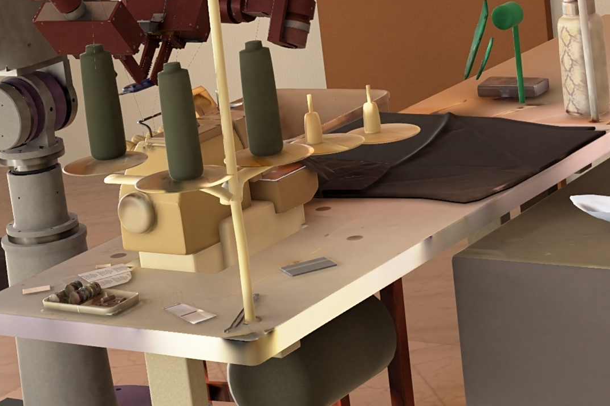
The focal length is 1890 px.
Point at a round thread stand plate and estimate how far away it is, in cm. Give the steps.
Pixel: (85, 168)
Opposite edges: (62, 169), (147, 158)
Apparent size = sqrt((147 - 62)**2 + (169 - 158)**2) = 86 px
True size ~ 12.5 cm
Distance from the camera = focal length * true size / apparent size = 1890 * 12.5 / 86 = 274.7 cm
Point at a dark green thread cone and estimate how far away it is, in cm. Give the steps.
Pixel: (181, 164)
Opposite edges: (171, 62), (187, 180)
Apparent size = sqrt((187 - 171)**2 + (180 - 62)**2) = 119 px
True size ~ 16.7 cm
Distance from the camera = focal length * true size / apparent size = 1890 * 16.7 / 119 = 265.2 cm
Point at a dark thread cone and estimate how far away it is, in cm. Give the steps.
Pixel: (263, 117)
Opposite edges: (252, 40), (267, 155)
Apparent size = sqrt((267 - 252)**2 + (155 - 40)**2) = 116 px
True size ~ 16.9 cm
Distance from the camera = focal length * true size / apparent size = 1890 * 16.9 / 116 = 275.4 cm
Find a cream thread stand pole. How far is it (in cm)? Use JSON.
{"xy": [248, 290], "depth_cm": 267.3}
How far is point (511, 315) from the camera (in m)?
2.948
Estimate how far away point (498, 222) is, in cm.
361.0
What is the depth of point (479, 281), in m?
2.965
